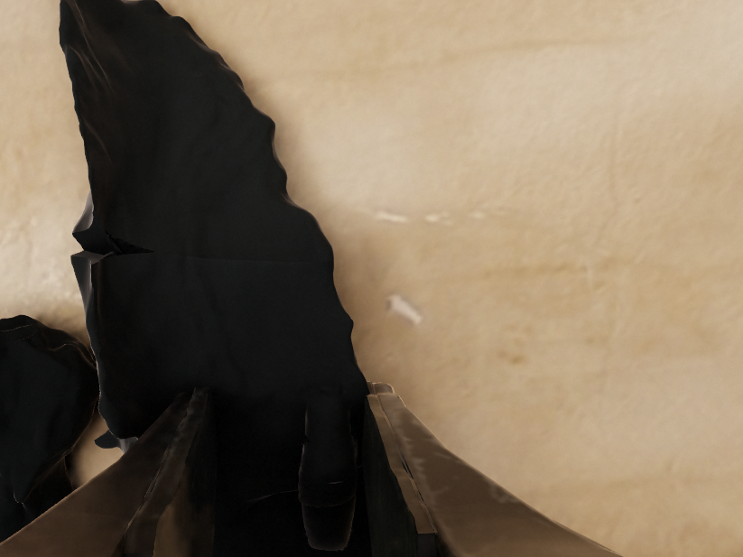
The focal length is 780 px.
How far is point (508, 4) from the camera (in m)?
0.151
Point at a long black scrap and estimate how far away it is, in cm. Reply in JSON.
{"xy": [251, 313], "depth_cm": 13.8}
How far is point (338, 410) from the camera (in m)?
0.137
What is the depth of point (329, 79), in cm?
16.0
